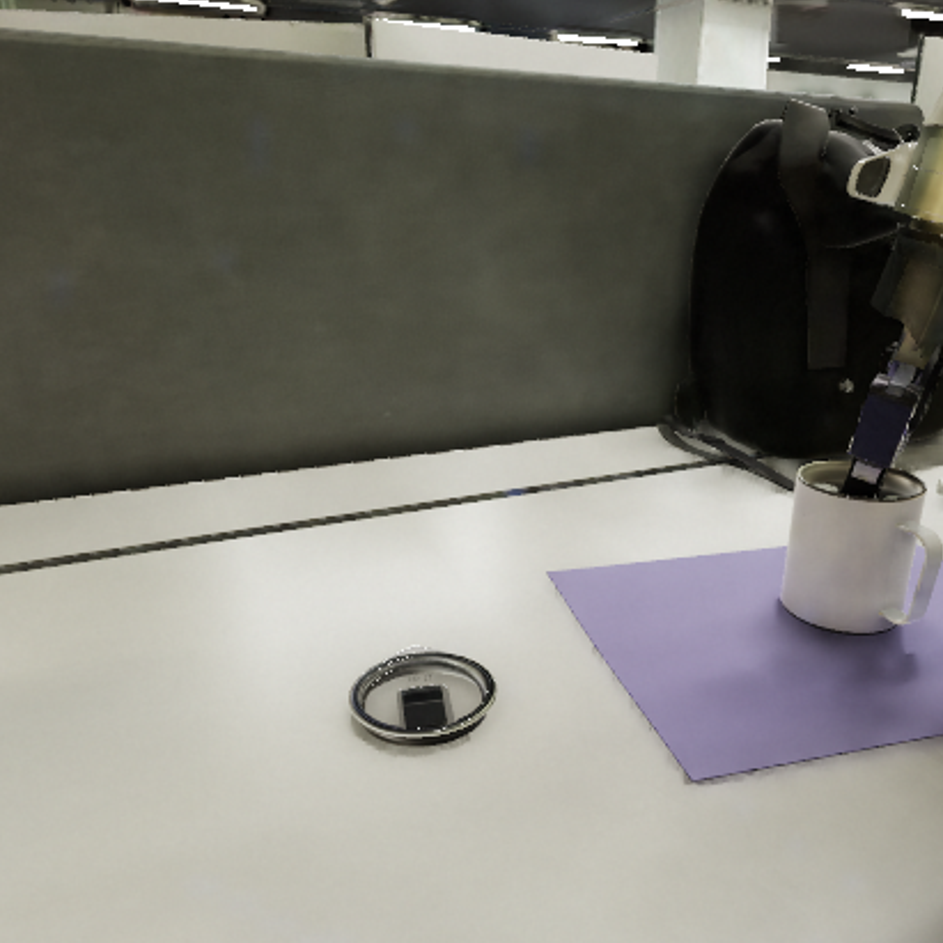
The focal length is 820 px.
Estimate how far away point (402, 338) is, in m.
0.911
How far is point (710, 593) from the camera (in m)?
0.623
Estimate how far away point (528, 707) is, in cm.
48.4
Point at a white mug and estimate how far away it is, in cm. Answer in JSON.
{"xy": [836, 590], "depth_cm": 55.7}
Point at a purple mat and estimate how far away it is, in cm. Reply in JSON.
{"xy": [712, 673], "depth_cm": 51.7}
